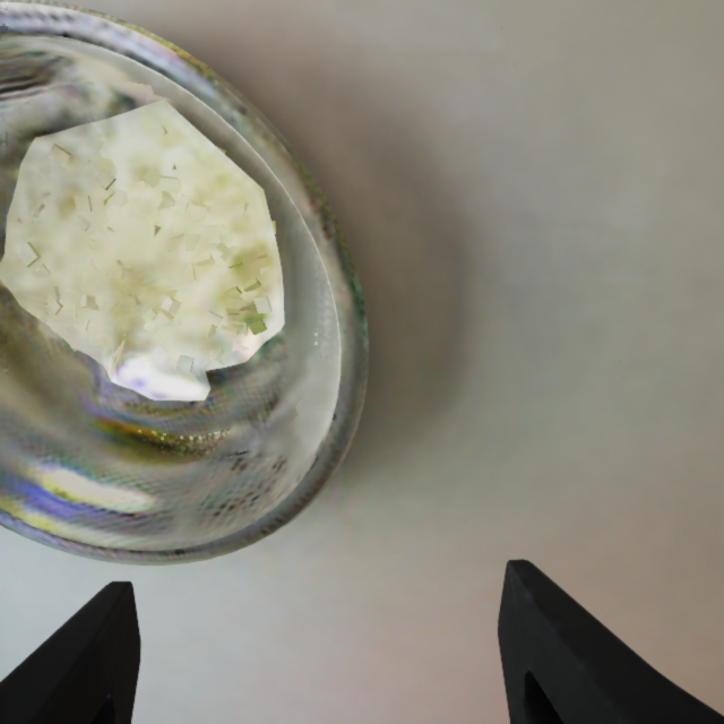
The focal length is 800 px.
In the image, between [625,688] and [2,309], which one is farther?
[2,309]

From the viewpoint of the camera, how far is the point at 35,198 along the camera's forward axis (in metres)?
0.20

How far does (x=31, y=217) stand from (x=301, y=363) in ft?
0.26

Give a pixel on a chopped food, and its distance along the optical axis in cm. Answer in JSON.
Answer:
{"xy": [156, 266], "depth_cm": 20.0}

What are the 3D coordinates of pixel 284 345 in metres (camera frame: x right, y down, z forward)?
(-0.021, -0.004, 0.216)

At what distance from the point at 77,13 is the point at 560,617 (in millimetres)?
132

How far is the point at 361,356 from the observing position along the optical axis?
170 millimetres

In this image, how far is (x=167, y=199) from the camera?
19.3cm

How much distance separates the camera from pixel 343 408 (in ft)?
0.58

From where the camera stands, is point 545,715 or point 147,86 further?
point 147,86

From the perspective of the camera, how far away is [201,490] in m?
0.23

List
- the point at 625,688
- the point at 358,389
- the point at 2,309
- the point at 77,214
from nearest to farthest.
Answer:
the point at 625,688 → the point at 358,389 → the point at 77,214 → the point at 2,309

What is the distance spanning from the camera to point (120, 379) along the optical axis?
21.3cm

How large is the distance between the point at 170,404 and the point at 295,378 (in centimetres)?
4.0

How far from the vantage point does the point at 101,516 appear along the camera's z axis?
219mm

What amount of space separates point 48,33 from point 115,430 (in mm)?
121

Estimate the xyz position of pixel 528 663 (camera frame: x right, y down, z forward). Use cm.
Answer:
(2.1, 3.8, 10.0)

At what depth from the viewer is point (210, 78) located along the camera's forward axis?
0.15 metres
